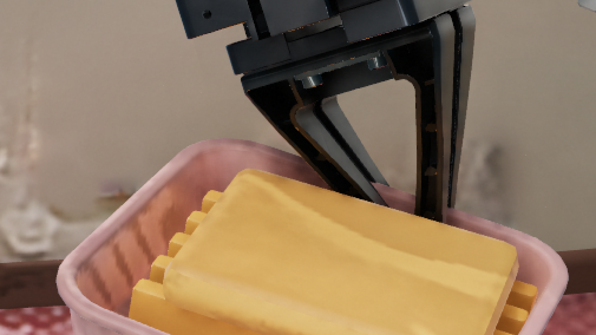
Input: Compute the depth of the spot at (x=519, y=190) in camera coordinates. Measure in mm.
Output: Approximately 791 millimetres
Input: Estimate the camera's range to the spot at (x=526, y=169). Measure in mm.
Output: Approximately 796 millimetres
Input: How far back from the lens is the spot at (x=516, y=84) (mm)?
Output: Approximately 818 millimetres
Input: Please tell me the depth of the spot at (x=420, y=13) as seen from the camera. Measure in mm.
Output: Approximately 464 millimetres
Input: Judging from the image, how far is the spot at (x=519, y=190) from the spot at (x=420, y=13) (mm)?
Output: Approximately 339 millimetres
Input: I want to know how far the spot at (x=249, y=326) is from the camera. Measure in mm.
Output: Approximately 457 millimetres
Input: How far is the spot at (x=431, y=232) from the spot at (x=516, y=84) (mm)?
Output: Approximately 338 millimetres
